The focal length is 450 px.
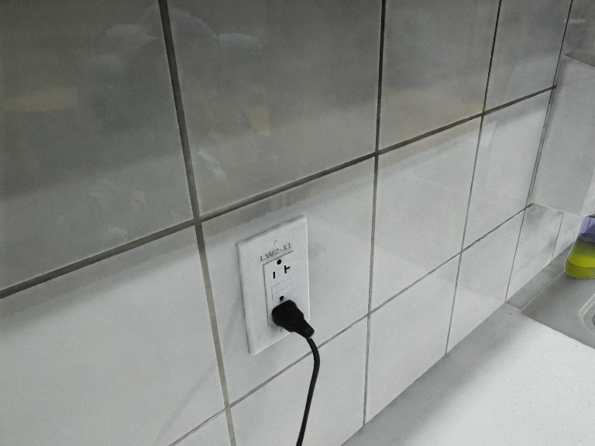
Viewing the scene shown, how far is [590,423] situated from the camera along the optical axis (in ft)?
2.071

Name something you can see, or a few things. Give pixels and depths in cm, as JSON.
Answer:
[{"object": "black power cord", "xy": [314, 376], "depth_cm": 39.2}, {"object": "socket", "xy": [283, 253], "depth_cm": 39.8}]

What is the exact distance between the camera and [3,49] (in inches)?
8.79

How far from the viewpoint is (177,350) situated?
14.30 inches

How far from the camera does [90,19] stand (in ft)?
0.801

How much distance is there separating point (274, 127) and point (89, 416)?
255 millimetres

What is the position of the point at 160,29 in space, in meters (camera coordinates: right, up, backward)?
(-0.082, 0.116, -0.270)

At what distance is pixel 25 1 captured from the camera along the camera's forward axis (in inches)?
8.78

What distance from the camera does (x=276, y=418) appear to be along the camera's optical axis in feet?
1.605

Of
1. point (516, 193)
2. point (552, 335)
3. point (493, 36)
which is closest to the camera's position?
point (493, 36)

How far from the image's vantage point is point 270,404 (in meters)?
0.473

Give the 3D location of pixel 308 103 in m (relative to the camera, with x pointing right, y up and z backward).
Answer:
(0.009, 0.097, -0.367)

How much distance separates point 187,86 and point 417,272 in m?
0.404

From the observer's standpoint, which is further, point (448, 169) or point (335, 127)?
point (448, 169)

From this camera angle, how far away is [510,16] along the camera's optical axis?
52.9 cm

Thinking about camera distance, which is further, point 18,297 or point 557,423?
point 557,423

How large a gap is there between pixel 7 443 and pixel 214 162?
229 millimetres

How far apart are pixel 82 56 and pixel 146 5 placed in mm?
48
